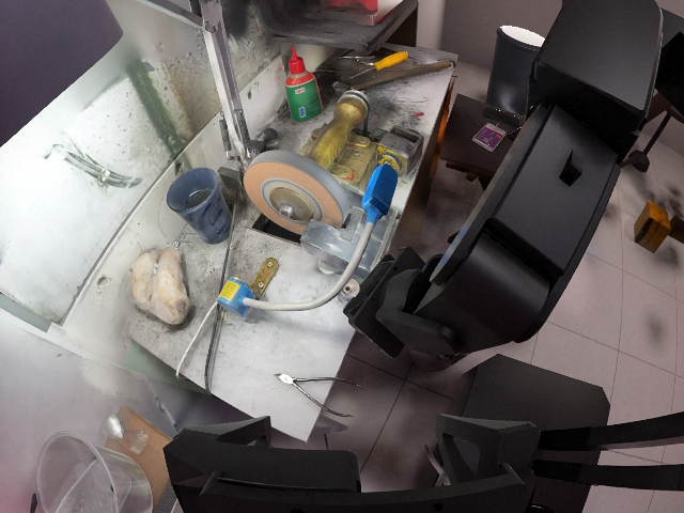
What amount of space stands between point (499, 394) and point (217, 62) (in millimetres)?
1149

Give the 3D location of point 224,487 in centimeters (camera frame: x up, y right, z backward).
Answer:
(-6.9, -3.5, -7.6)

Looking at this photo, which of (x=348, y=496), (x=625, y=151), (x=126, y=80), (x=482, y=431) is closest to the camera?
(x=348, y=496)

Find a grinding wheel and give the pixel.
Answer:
(289,197)

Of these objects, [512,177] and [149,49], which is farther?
[149,49]

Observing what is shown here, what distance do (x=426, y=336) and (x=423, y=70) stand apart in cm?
67.8

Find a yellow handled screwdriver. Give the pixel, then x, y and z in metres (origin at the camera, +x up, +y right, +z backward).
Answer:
[399,57], at (0.502, 0.144, -0.707)

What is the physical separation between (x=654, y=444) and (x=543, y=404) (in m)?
0.571

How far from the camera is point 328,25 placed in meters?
0.498

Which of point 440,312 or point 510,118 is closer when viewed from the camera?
point 440,312

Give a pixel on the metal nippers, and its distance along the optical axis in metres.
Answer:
[288,377], 0.371 metres

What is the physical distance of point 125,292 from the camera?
0.396 metres

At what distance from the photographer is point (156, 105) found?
36.1 cm

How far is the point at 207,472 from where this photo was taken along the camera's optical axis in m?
0.086

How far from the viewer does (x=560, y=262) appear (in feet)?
0.549

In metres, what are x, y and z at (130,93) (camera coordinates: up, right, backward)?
(0.205, -0.266, -0.314)

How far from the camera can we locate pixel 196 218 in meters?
0.412

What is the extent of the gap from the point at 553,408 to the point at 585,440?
373 mm

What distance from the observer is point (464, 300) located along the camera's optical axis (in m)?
0.186

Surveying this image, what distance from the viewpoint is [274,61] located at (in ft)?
1.858
